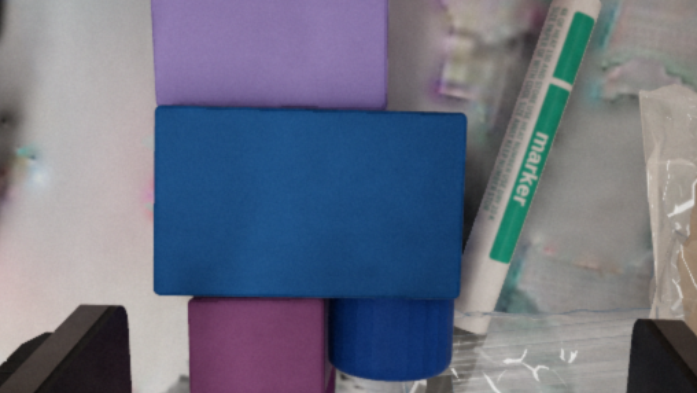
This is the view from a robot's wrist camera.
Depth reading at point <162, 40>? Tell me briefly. Depth: 0.180m.
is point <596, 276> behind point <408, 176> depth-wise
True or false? True
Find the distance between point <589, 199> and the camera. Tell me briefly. About 0.233m from the camera.
